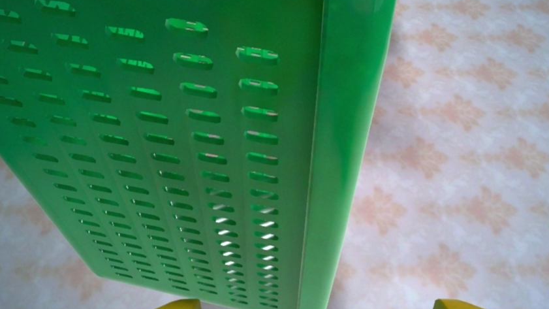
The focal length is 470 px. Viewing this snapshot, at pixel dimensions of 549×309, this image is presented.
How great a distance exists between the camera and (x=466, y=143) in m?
0.58

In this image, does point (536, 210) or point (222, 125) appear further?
point (536, 210)

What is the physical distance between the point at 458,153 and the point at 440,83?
0.12 metres

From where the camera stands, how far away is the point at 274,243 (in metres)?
0.14

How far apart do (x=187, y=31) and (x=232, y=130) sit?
24 mm

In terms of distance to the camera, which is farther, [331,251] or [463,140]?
[463,140]

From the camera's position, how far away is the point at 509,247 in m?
0.50

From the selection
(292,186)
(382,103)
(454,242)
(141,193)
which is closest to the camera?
(292,186)

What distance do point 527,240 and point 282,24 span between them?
517mm

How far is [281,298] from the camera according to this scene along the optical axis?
0.565ft

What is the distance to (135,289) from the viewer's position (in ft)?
1.57

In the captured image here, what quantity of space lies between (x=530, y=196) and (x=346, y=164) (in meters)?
0.54

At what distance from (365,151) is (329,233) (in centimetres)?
49.2

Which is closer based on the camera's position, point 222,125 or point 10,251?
point 222,125

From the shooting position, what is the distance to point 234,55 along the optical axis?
0.08m

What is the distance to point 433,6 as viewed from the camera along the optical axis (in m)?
0.73

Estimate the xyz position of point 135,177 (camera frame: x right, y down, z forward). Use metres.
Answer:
(-0.037, 0.006, 0.126)

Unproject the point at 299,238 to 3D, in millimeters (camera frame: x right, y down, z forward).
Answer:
(7, 24, 132)

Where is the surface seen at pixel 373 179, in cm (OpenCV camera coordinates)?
(11.6, 2.9, 55.2)

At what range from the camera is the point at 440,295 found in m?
0.47

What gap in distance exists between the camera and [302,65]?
0.264 feet

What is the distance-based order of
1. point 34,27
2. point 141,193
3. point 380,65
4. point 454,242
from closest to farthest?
point 380,65 < point 34,27 < point 141,193 < point 454,242

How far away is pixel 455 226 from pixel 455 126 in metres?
0.14
